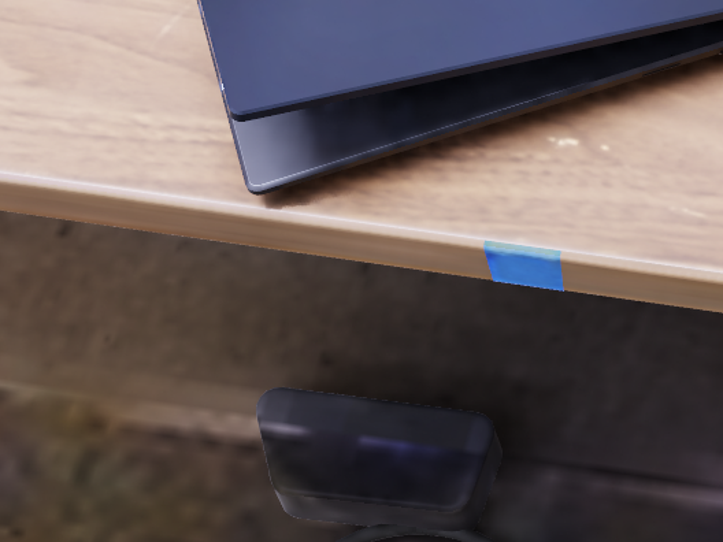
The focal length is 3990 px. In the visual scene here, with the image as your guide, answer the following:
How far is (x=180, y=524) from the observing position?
81.47 inches

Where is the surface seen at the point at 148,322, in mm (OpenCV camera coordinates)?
(-114, 27, 2137)

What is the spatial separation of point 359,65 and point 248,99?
0.03 meters

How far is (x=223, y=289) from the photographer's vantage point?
2.14m

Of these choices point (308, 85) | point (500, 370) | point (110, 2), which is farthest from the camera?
point (500, 370)

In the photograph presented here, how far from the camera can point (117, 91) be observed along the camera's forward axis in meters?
1.14

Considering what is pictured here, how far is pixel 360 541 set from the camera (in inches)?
80.15

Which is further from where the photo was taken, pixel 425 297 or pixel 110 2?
pixel 425 297

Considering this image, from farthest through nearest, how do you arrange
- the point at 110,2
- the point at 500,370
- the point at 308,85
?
the point at 500,370 > the point at 110,2 > the point at 308,85

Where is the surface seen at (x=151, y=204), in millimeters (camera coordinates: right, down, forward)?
(-59, -19, 1122)

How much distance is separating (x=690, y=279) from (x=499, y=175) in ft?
0.21

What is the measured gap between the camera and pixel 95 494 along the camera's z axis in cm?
208.9

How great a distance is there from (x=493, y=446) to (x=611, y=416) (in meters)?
0.07

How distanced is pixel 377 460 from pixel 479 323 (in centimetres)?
10.9

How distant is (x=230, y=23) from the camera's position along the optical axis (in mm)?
1086

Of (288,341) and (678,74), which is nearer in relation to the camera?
(678,74)

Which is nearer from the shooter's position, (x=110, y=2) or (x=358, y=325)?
(x=110, y=2)

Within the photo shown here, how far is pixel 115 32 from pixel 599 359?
94.6 centimetres

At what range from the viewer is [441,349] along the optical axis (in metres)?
2.09

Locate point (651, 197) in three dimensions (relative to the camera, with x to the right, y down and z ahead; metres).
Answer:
(0.079, -0.020, 1.087)

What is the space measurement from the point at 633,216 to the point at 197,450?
1023 mm

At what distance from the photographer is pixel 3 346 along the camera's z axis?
214.7 centimetres

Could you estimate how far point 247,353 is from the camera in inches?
83.25
